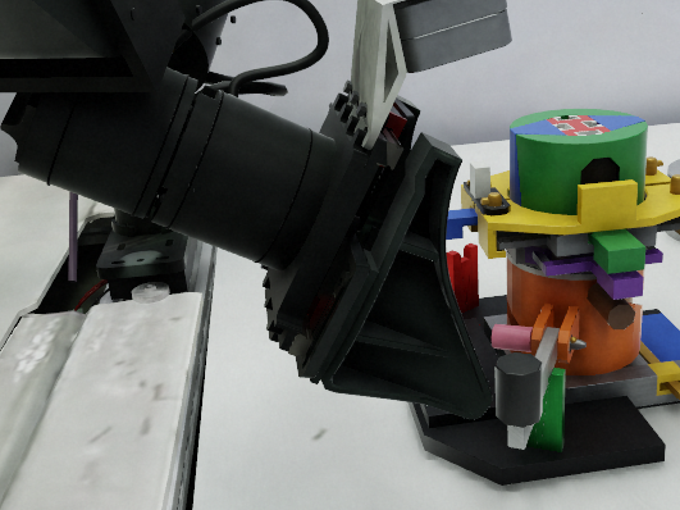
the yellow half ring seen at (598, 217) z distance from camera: 18.2 inches
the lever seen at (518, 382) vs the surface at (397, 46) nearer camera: the surface at (397, 46)
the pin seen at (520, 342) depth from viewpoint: 19.1 inches
